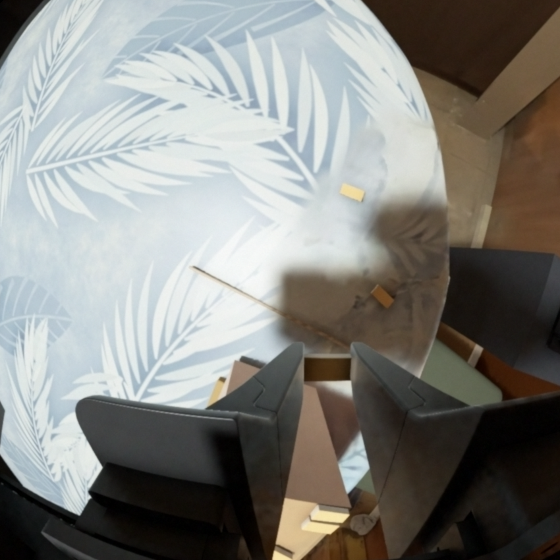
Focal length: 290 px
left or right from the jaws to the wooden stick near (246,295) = left
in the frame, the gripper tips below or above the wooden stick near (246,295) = below
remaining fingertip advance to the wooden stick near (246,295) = 5.7 in
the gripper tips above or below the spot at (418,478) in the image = above
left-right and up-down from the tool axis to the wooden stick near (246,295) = left 2.4 in, down 1.0 in
